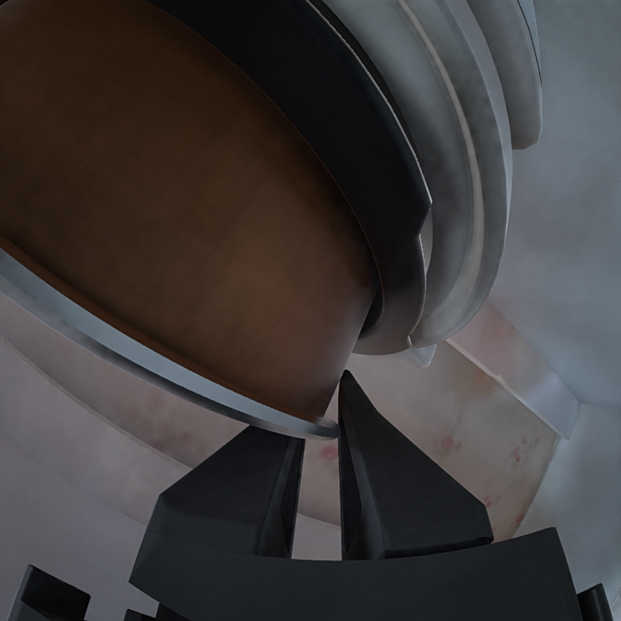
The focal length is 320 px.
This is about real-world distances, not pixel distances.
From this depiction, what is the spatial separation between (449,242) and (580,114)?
0.22m

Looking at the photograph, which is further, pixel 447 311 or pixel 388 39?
pixel 447 311

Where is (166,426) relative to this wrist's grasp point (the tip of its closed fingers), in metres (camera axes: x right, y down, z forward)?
(-0.168, 0.106, 0.204)

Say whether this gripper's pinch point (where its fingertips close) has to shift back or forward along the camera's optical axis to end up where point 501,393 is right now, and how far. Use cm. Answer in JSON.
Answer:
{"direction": "forward", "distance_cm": 37.0}

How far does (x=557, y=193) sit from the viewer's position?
0.703 feet

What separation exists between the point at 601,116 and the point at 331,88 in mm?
255

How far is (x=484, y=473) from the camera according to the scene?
463mm

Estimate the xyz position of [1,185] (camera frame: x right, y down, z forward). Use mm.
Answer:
(-35, -14, 22)

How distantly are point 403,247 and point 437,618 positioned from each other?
0.06 m

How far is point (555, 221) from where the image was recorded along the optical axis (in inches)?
9.51

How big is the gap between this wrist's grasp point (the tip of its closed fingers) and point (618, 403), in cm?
73.8

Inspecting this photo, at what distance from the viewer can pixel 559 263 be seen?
28.2 cm

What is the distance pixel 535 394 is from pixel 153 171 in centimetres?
63.6

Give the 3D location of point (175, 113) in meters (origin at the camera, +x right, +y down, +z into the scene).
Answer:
(-0.018, -0.026, 0.033)

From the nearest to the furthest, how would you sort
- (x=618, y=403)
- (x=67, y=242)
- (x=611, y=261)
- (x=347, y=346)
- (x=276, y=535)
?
(x=67, y=242)
(x=276, y=535)
(x=347, y=346)
(x=611, y=261)
(x=618, y=403)

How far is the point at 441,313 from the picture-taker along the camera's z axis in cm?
10.1

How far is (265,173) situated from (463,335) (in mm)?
436

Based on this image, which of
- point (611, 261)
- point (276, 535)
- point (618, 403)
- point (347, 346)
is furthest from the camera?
point (618, 403)

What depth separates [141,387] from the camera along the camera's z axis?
1.036 feet

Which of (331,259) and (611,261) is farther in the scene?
(611,261)

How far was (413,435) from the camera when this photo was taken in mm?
419

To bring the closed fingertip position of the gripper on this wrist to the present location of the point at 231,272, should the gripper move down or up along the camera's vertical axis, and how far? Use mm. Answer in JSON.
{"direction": "up", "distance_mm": 31}

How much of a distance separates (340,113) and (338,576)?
2.40 inches

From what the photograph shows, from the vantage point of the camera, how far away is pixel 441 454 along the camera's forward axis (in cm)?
43.3

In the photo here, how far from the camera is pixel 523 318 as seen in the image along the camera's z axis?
41.9 cm

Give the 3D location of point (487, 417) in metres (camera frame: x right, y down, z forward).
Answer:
(0.305, 0.185, 0.470)
